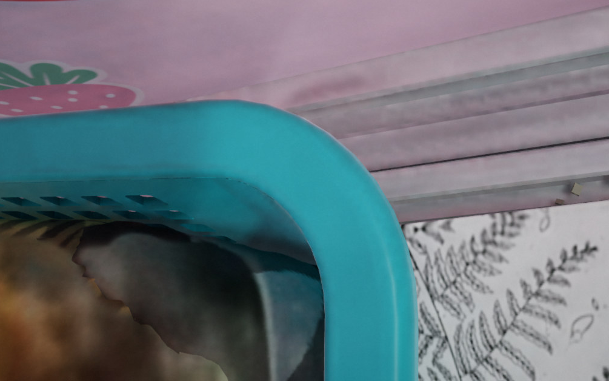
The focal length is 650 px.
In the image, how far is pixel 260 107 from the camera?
0.402 feet

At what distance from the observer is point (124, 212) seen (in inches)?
6.69

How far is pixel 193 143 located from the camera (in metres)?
0.126

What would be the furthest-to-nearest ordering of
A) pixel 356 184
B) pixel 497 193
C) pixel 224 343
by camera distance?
pixel 497 193 > pixel 224 343 > pixel 356 184

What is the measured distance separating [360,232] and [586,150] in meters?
0.118

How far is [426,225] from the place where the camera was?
21.2 cm

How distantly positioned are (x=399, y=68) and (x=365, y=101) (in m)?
0.022

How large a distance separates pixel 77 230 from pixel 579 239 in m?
0.141

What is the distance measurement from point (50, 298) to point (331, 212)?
0.239ft

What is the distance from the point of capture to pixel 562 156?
202 millimetres

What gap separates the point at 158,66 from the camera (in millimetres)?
231

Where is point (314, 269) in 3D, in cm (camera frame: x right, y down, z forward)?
(0.3, 2.2, 18.3)

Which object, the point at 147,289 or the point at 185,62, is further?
the point at 185,62

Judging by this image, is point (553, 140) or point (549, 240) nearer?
point (549, 240)

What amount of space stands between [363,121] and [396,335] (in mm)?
162

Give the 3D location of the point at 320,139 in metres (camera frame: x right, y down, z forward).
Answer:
(0.003, -0.009, 0.117)

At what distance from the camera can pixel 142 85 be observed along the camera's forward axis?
25.2cm

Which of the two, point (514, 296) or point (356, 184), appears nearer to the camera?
point (356, 184)

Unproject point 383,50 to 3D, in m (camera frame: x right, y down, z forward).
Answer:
(0.029, -0.051, 0.238)

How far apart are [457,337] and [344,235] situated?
0.356 feet

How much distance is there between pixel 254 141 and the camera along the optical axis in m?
0.121

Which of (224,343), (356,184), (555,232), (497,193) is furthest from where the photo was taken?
(497,193)

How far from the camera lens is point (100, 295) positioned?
0.146m
